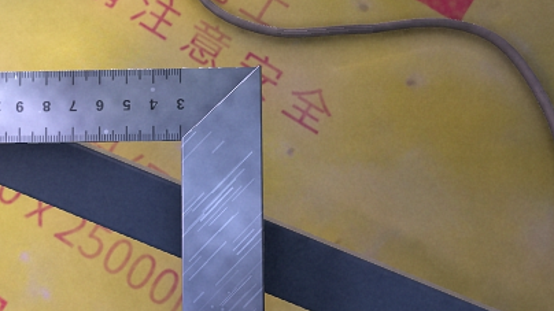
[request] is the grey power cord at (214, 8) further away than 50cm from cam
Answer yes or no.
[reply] No.
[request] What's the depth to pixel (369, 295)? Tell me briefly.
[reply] Roughly 12.8cm.
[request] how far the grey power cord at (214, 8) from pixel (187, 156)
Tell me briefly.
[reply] It's about 18.5cm.
